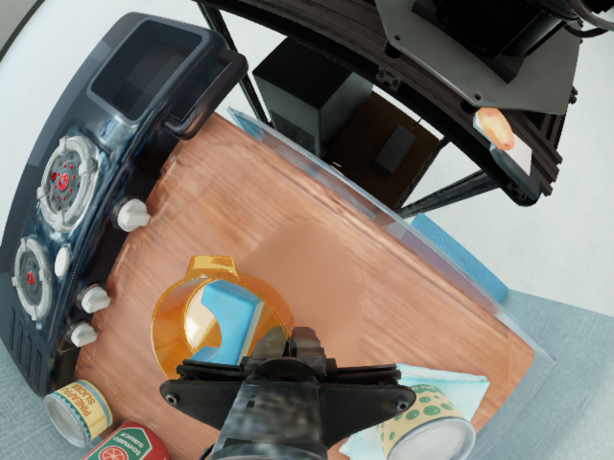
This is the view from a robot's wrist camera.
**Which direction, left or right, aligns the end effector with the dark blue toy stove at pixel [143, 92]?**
I'd say left.

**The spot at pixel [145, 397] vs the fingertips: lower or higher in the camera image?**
The spot at pixel [145, 397] is lower in the camera image.

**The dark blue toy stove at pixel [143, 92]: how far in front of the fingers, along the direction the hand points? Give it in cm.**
Approximately 5.0 centimetres.

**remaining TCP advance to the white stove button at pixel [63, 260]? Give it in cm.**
Approx. 1.5 centimetres.

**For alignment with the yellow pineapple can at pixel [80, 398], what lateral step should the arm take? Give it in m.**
Maybe 0.231 metres left.

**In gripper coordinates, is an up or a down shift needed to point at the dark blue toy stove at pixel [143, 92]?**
Go up.

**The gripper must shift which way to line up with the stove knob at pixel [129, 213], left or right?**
Left for the stove knob at pixel [129, 213].

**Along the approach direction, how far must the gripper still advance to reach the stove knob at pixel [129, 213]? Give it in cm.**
Looks like 2.7 centimetres.

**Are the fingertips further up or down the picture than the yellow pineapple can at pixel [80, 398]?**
The fingertips are further up in the picture.

